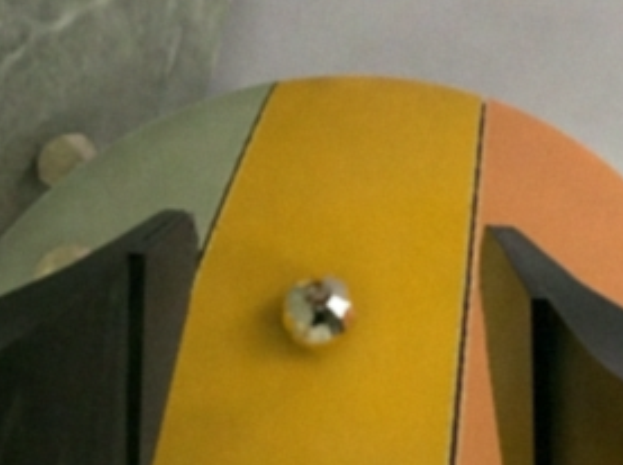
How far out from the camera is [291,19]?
56.7cm

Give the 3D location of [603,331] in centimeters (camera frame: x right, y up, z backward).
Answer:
(3.4, -1.1, -9.0)

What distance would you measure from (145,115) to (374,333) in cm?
22.9

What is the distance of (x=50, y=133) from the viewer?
0.324 meters

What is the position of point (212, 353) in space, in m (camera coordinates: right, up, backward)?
(-0.027, -0.033, -0.224)

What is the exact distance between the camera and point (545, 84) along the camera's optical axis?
1.678 feet

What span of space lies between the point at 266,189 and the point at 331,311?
0.212 feet

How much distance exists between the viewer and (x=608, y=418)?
0.079 m

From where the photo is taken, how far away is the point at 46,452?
3.85 inches

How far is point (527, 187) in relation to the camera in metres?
0.248

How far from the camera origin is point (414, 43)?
0.540 metres

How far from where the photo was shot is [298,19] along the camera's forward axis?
56.6cm

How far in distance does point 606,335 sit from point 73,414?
67 millimetres

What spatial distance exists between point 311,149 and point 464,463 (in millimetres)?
119

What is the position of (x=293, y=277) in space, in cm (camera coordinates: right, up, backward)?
(-0.5, -1.3, -23.5)

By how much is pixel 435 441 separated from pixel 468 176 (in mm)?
90

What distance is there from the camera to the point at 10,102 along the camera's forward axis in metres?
0.295
